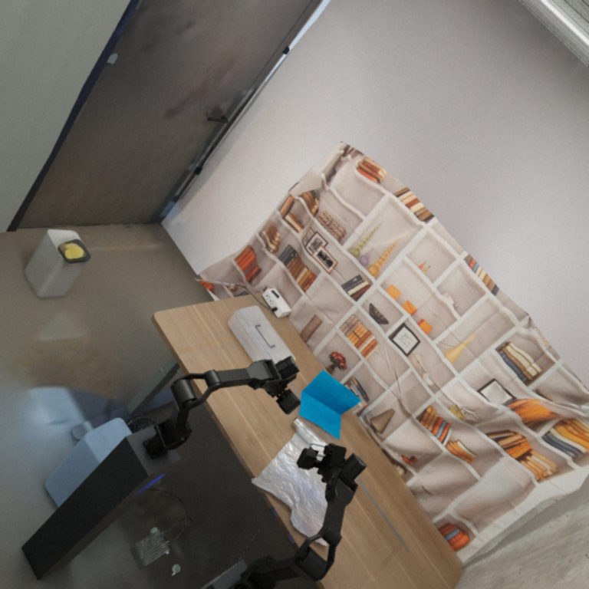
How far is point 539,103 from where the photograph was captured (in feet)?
8.82

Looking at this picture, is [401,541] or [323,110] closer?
[401,541]

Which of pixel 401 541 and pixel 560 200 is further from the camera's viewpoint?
pixel 560 200

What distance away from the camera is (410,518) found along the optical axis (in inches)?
95.13

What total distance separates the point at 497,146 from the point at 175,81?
1.66m

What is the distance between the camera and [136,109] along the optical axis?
120.34 inches

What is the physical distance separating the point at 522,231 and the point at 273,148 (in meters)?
1.53

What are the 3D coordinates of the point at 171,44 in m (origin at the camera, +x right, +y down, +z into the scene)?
(-0.594, -1.205, 2.833)

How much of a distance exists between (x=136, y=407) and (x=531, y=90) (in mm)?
2396

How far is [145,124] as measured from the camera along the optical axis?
10.480 ft

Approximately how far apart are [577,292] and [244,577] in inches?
77.40

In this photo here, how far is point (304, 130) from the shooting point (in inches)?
133.70

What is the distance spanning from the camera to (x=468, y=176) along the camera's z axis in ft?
9.55

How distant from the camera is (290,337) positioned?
8.834 feet

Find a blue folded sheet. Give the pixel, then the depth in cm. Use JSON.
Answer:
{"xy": [327, 406], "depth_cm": 253.6}

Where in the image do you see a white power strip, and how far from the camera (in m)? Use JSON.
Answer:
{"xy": [280, 307], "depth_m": 2.710}

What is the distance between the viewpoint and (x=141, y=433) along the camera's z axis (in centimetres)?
185.2

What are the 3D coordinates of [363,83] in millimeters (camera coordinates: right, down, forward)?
(373, -1135, 3152)

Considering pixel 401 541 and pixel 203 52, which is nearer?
pixel 401 541
